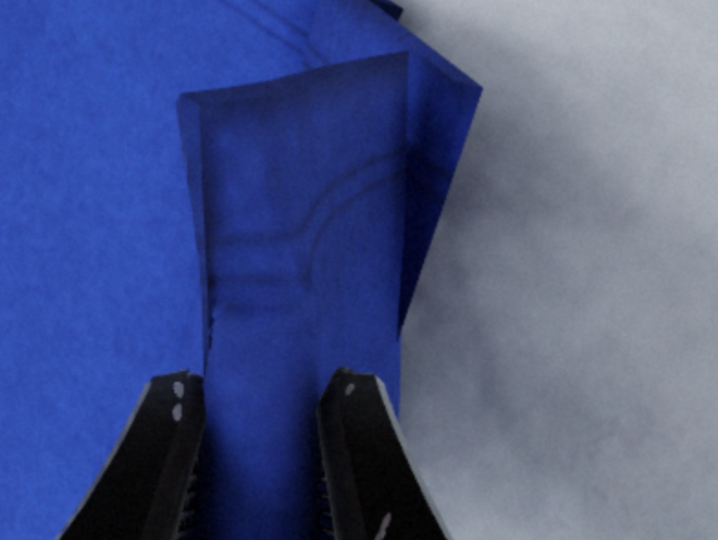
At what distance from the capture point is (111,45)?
0.936 feet

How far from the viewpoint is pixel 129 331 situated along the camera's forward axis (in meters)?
0.29

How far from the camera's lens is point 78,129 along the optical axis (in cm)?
29.4

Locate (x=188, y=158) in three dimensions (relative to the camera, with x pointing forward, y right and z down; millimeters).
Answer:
(128, -18, -12)

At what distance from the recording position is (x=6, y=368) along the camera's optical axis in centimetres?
31.6

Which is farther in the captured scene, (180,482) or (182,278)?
(182,278)

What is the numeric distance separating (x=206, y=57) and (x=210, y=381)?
165mm

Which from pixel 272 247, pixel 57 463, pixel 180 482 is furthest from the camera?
pixel 57 463

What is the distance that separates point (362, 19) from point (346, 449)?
13.4 centimetres

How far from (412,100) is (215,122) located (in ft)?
0.26

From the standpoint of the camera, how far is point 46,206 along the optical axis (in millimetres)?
302

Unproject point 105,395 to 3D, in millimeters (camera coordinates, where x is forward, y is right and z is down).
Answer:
(299, -64, 32)

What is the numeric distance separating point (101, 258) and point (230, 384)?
18.5 centimetres

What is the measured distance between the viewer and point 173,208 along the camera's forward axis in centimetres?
28.2

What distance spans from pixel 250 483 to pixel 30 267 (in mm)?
209

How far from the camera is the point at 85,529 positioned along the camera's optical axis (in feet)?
0.33

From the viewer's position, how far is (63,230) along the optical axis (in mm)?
300

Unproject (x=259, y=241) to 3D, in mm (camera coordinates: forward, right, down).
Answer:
(130, -11, -3)

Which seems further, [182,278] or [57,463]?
[57,463]

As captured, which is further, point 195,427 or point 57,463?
point 57,463

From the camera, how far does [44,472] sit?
0.31 m

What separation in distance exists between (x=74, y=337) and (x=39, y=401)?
23 mm

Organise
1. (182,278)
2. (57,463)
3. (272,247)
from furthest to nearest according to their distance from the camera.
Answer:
(57,463), (182,278), (272,247)
